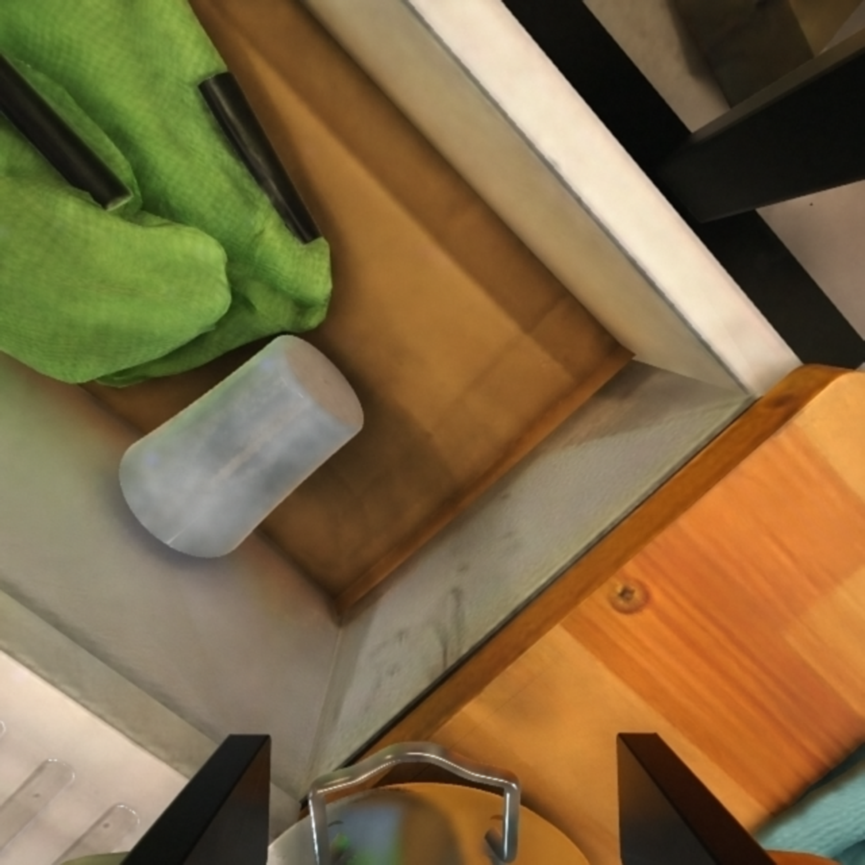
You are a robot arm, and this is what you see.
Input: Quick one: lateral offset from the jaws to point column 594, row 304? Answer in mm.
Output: 47 mm right
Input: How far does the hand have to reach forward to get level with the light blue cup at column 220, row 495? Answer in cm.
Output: ~6 cm
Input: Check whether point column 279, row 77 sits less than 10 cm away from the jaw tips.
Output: No
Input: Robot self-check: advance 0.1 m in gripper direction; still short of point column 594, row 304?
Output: No
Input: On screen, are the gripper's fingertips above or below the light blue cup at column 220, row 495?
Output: Below
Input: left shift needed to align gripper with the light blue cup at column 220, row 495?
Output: Yes
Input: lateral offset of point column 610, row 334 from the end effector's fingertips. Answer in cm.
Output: 6 cm right
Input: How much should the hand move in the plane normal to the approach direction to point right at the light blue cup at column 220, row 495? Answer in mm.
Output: 66 mm left, 49 mm up
